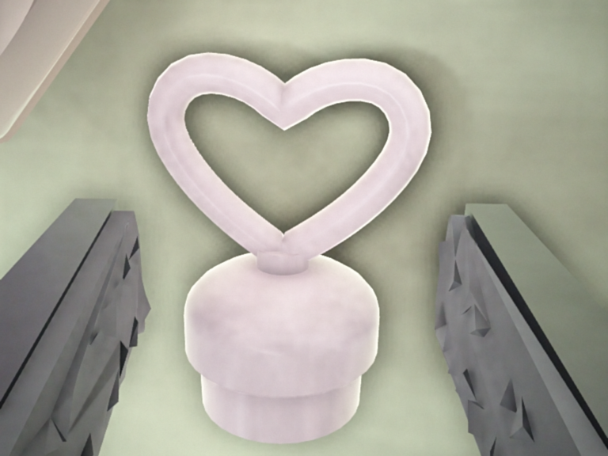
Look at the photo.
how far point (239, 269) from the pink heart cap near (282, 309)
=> Straight line: 0.9 centimetres.
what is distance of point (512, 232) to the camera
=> 6.6 centimetres.
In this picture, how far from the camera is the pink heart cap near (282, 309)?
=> The pink heart cap near (282, 309) sits about 6.8 centimetres away.
